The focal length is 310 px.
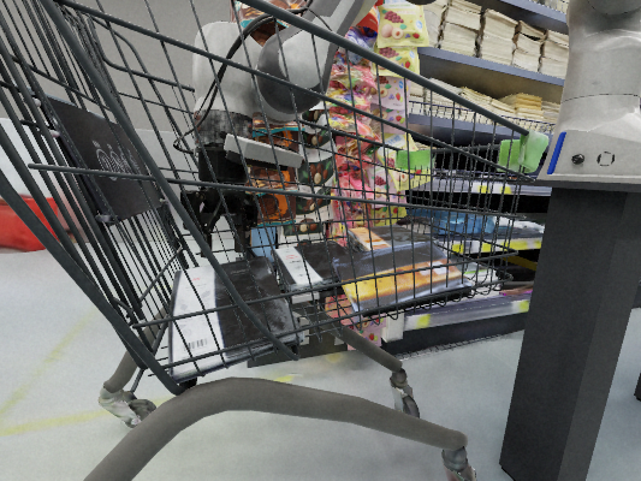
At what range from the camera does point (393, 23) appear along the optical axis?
82.3 centimetres

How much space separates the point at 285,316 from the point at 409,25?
85.4 centimetres

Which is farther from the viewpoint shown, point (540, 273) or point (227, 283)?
point (540, 273)

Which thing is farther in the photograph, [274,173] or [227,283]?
[274,173]

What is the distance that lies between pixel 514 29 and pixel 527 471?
4.203 feet

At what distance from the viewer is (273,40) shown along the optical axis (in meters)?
0.409

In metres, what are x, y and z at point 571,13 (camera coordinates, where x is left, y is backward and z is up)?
(-0.464, -0.541, 0.419)

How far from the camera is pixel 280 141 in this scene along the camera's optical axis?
0.804 m

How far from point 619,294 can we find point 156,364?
0.700 meters

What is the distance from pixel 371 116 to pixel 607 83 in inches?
17.91

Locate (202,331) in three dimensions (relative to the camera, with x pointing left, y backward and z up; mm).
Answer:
(139, -378, -108)

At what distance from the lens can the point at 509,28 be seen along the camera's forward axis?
100.2cm

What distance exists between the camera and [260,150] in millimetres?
440

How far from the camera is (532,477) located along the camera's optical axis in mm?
606

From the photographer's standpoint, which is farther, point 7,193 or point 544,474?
point 544,474

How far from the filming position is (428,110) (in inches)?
39.11

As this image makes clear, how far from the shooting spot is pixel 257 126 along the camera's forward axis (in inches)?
30.30
